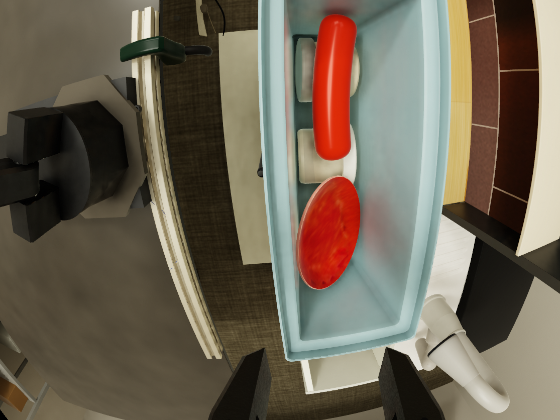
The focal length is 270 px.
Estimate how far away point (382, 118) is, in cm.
19.9
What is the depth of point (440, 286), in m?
0.360
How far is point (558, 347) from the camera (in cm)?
82.5
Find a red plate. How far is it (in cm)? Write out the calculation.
Pixel: (336, 214)
Endpoints: (314, 288), (342, 176)
Apparent span = sqrt((342 - 314)**2 + (288 - 176)**2) = 115 px
Physical span ~ 9.3 cm
Distance from the camera = focal length * physical span / apparent span = 270 * 9.3 / 115 = 21.8 cm
